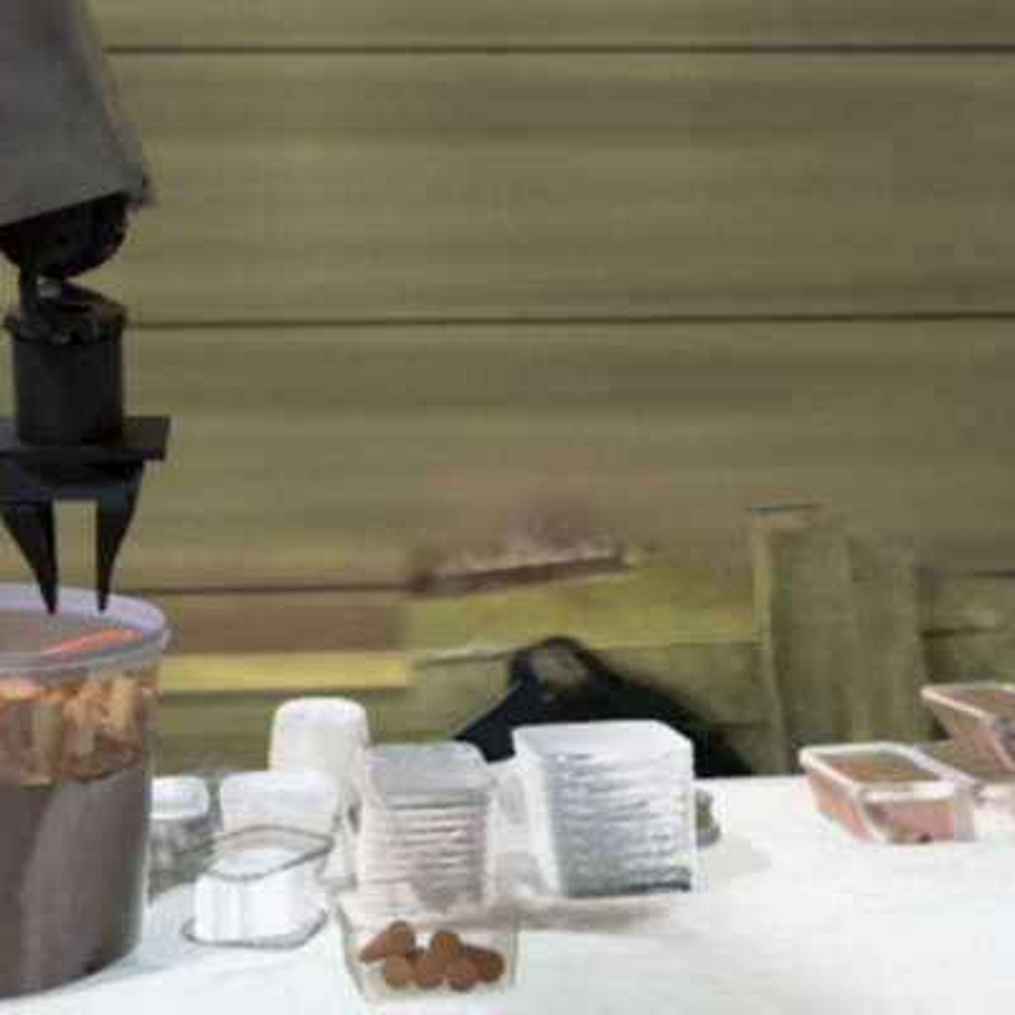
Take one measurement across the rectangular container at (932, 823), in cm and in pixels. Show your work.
Physical size ≈ 9.4 cm
Edge pixels: (814, 803), (953, 827)
Size in pixels = √((953 - 814)² + (827 - 803)²) = 141 px
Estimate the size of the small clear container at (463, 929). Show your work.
Physical size ≈ 9.2 cm
Edge pixels: (342, 945), (520, 927)
Size in pixels = √((520 - 342)² + (945 - 927)²) = 179 px
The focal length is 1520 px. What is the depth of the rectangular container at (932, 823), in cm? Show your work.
Depth = focal length × physical size / size in pixels = 1520 × 9.4 / 141 = 101.3 cm
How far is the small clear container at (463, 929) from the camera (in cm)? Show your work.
Depth = focal length × physical size / size in pixels = 1520 × 9.2 / 179 = 78.1 cm
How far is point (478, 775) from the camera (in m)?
0.930
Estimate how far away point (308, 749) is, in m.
1.021
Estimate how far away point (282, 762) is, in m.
1.032
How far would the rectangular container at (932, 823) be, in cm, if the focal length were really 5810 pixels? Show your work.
Depth = focal length × physical size / size in pixels = 5810 × 9.4 / 141 = 387.3 cm
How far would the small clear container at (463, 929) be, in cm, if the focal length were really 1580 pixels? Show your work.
Depth = focal length × physical size / size in pixels = 1580 × 9.2 / 179 = 81.2 cm
